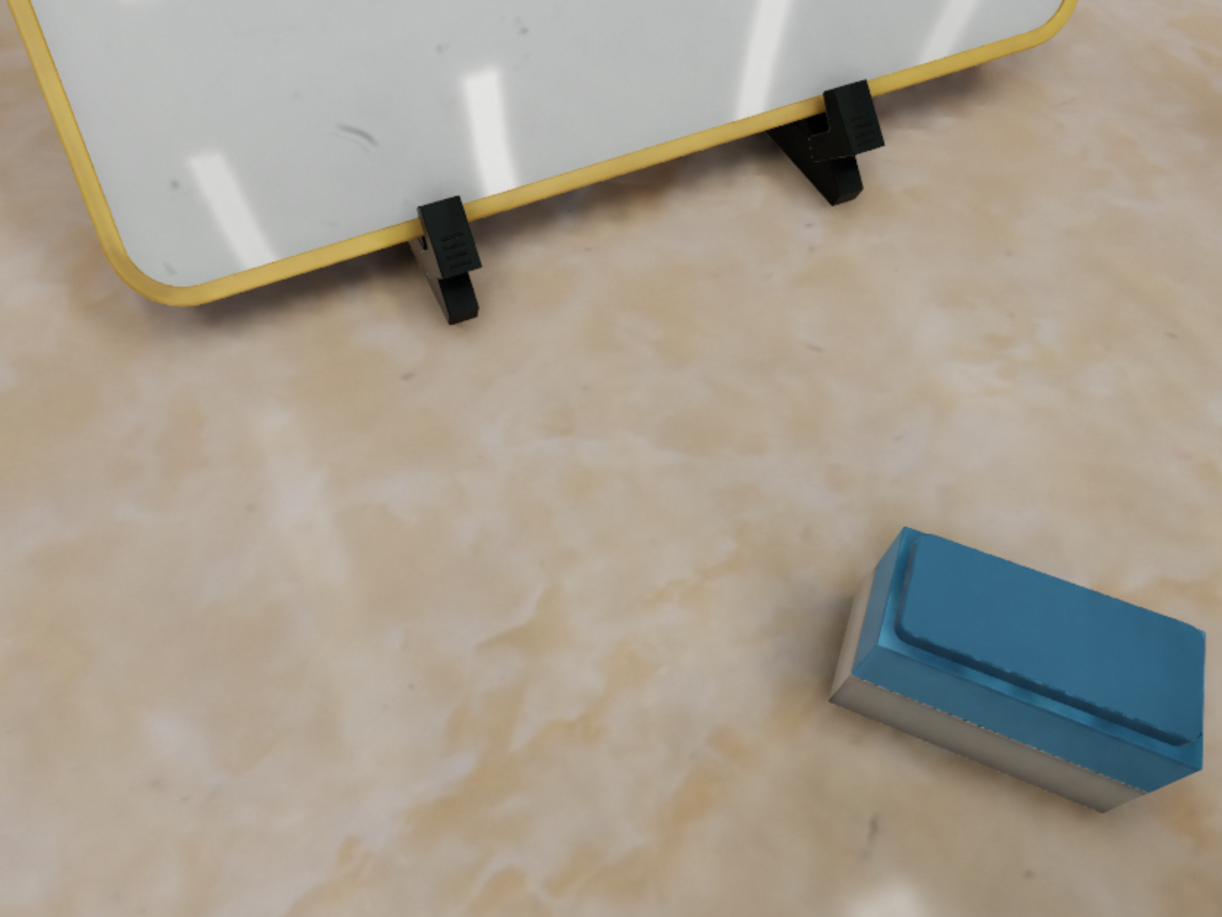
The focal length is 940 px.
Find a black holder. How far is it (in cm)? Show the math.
Pixel: (809, 144)
Opposite edges: (800, 170), (878, 119)
Size in pixels = √((878 - 800)² + (170 - 119)²) = 93 px
True size ≈ 3.5 cm
Distance = focal length × true size / size in pixels = 940 × 3.5 / 93 = 35.4 cm
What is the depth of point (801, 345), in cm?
30.0
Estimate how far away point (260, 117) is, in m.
0.280
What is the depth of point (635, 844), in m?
0.217
